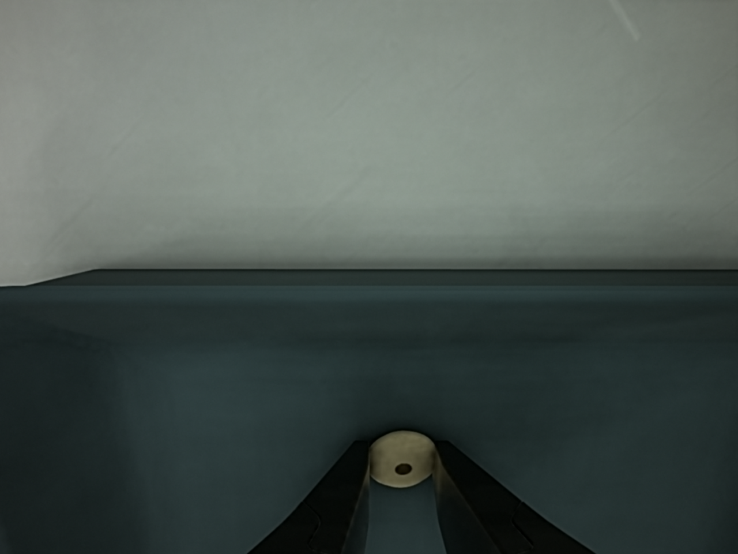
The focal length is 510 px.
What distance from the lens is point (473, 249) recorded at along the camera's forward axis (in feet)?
0.427

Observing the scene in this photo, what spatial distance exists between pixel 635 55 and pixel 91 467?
0.162m

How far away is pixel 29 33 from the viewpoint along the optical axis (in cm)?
11.1

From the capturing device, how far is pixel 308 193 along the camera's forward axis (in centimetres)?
12.4

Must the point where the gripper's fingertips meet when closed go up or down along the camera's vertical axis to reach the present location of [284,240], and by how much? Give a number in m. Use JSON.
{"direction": "up", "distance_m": 0.055}

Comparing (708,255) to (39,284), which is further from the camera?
(708,255)

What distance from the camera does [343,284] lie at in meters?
0.105

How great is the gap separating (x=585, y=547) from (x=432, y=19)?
0.106 meters

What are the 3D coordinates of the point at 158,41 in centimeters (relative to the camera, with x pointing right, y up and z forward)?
(-4.6, 5.1, 11.2)

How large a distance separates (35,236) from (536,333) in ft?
0.406

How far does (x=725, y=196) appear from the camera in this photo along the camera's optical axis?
0.415 feet

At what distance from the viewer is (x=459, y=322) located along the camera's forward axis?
0.110 m

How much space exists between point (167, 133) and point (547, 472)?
5.20 inches

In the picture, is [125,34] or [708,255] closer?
[125,34]

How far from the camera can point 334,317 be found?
107 millimetres

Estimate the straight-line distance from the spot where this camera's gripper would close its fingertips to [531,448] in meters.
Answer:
0.035

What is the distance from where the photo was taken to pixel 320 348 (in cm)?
12.5

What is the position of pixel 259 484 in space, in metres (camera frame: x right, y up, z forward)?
(-0.030, -0.058, 0.142)

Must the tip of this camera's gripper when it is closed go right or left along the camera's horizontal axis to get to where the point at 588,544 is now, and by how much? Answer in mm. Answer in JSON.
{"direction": "right", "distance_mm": 55}

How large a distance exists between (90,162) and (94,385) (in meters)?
0.053

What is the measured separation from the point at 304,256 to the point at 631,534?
0.413 ft

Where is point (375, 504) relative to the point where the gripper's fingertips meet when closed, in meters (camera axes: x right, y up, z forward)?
(-0.008, -0.018, 0.009)

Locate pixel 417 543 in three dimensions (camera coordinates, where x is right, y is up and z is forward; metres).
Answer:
(0.014, -0.078, 0.151)

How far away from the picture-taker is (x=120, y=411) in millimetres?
130
